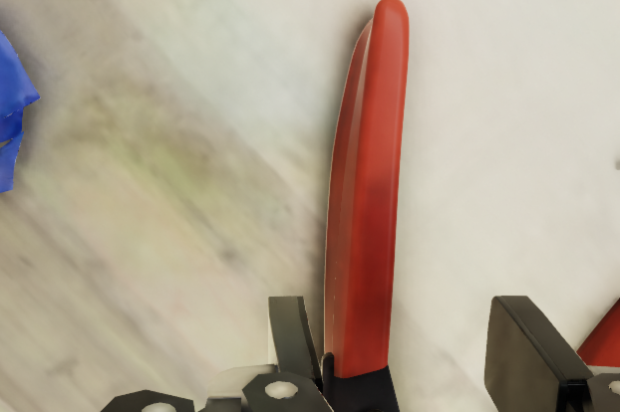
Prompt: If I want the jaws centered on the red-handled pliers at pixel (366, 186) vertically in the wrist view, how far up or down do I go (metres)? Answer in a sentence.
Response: The red-handled pliers at pixel (366, 186) are 0.027 m up.

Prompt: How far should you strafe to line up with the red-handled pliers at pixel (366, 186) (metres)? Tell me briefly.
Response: Probably 0.004 m to the left.

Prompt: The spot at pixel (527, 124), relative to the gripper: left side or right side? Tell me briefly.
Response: Going by the photo, right.

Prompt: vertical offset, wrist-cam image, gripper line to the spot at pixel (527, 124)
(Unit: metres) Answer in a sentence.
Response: That's 0.038 m up, gripper frame.

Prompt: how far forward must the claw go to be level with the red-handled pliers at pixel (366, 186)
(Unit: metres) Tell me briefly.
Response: 0.020 m along the approach axis.

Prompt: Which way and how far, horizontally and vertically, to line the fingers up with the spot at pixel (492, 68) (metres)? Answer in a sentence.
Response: Correction is 0.027 m to the right and 0.052 m up.

